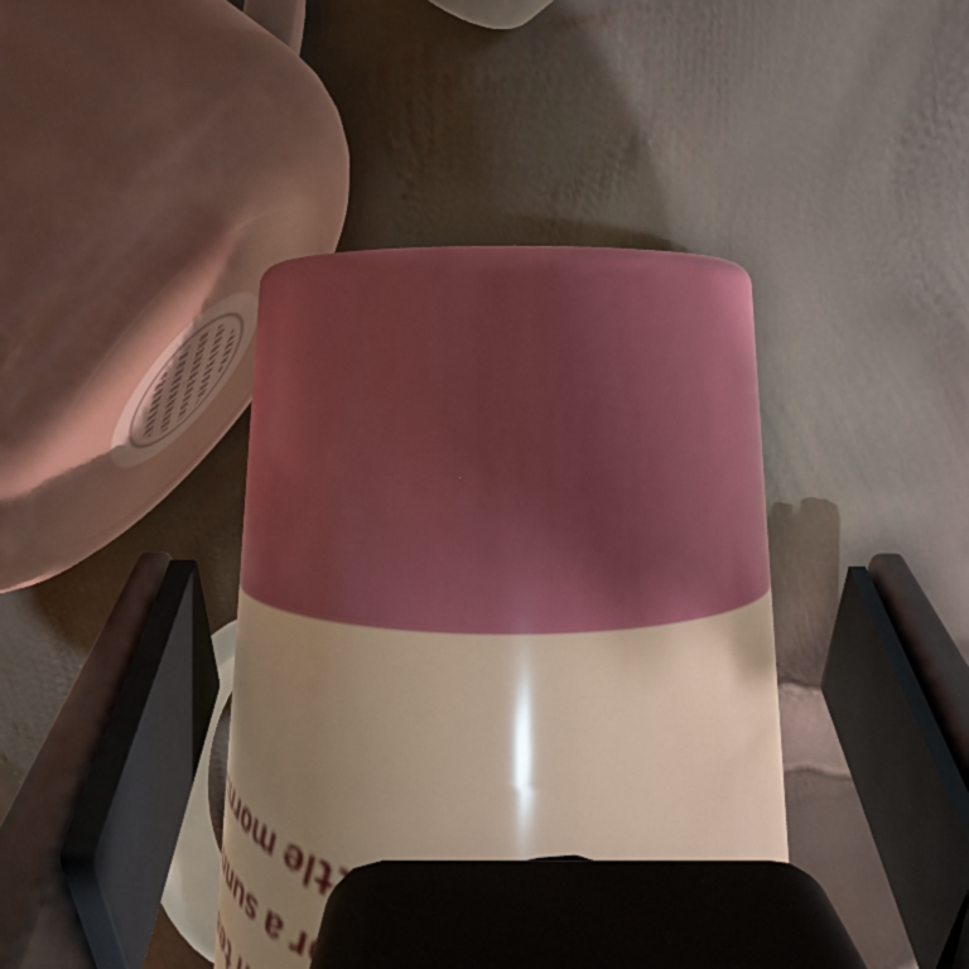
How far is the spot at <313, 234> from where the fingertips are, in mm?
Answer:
About 58mm from the spot at <313, 234>.
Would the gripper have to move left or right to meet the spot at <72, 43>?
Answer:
Left for the spot at <72, 43>.
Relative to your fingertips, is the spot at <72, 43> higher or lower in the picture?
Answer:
In the picture, the spot at <72, 43> appears higher than the fingertips.
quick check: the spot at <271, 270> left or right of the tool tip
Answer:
I'd say left.
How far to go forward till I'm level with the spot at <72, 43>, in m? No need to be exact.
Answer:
0.01m along the approach axis.
